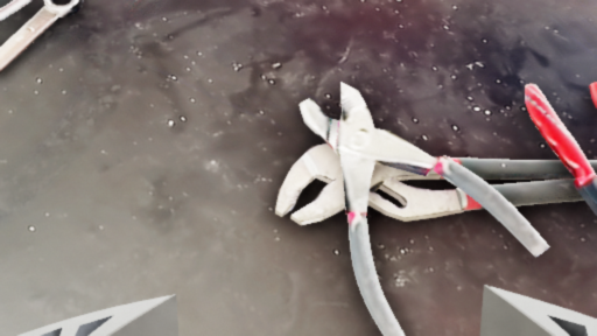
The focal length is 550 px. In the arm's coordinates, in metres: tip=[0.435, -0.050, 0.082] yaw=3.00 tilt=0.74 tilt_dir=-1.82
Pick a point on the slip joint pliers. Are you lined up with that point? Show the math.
Slip joint pliers: pixel (367, 145)
Going straight down, the gripper lands: below the picture
Gap right in the picture: about 0.043 m
Gap up in the picture: about 0.140 m
Picture right, in the arm's axes = (cos(yaw), sin(yaw)) = (cos(3.00), sin(3.00)) = (-0.990, 0.141)
Picture up, in the arm's axes = (-sin(yaw), cos(yaw)) = (-0.141, -0.990)
Move = gap right * picture right + gap up * picture up = 0.043 * (-0.990, 0.141) + 0.140 * (-0.141, -0.990) = (-0.062, -0.133) m
Goal = tip + move = (0.435, -0.050) + (-0.062, -0.133) = (0.373, -0.183) m
Length of the move = sqrt((-0.062)^2 + (-0.133)^2) = 0.147 m
Lined up (within 0.02 m)? 0.147 >= 0.02, so no
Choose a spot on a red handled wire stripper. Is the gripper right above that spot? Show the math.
Red handled wire stripper: pixel (561, 142)
Going straight down, the gripper lands: below the picture
Gap right in the picture: about 0.161 m
Gap up in the picture: about 0.145 m
Picture right, in the arm's axes = (cos(yaw), sin(yaw)) = (cos(3.00), sin(3.00)) = (-0.990, 0.141)
Picture up, in the arm's axes = (-sin(yaw), cos(yaw)) = (-0.141, -0.990)
Move = gap right * picture right + gap up * picture up = 0.161 * (-0.990, 0.141) + 0.145 * (-0.141, -0.990) = (-0.180, -0.121) m
Goal = tip + move = (0.435, -0.050) + (-0.180, -0.121) = (0.255, -0.171) m
Length of the move = sqrt((-0.180)^2 + (-0.121)^2) = 0.217 m
Lined up (within 0.02 m)? 0.217 >= 0.02, so no
